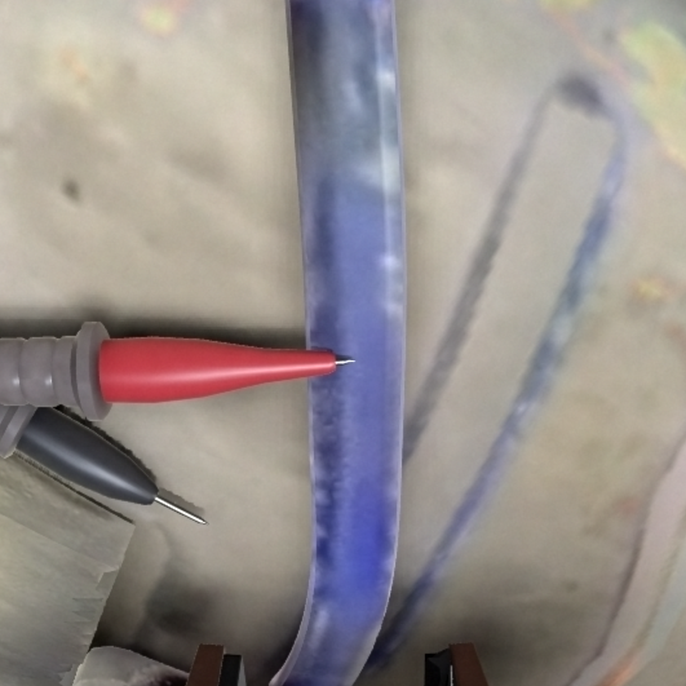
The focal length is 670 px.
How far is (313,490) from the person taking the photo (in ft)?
0.36

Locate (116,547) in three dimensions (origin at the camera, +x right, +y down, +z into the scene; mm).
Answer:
(-39, 37, 111)

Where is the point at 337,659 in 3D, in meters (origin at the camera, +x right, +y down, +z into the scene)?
(-0.001, 0.063, 0.123)

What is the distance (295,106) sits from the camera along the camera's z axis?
85mm

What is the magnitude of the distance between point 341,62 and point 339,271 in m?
0.03

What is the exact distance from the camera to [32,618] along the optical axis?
0.11m

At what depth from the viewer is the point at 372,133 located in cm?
8.6

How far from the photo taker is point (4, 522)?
0.10 metres

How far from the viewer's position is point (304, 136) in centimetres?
8.6

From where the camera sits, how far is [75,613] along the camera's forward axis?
0.11 m

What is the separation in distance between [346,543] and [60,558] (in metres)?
0.05

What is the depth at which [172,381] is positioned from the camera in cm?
9.0

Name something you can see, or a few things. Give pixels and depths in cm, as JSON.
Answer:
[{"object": "red multimeter probe", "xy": [84, 380], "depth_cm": 8.5}, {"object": "blue strip", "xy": [361, 531], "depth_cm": 11.0}]
